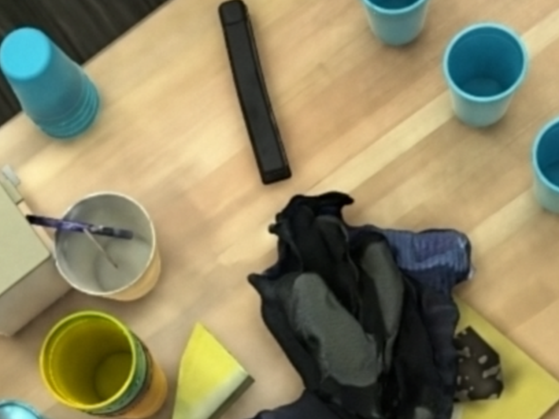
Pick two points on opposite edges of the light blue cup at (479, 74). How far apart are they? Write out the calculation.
Physical span ≈ 7.1 cm
Opposite edges: (445, 74), (524, 74)
Apparent span = 524 − 445 = 79 px
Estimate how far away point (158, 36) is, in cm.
149.8
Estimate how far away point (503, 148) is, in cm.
139.5
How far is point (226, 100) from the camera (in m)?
1.470
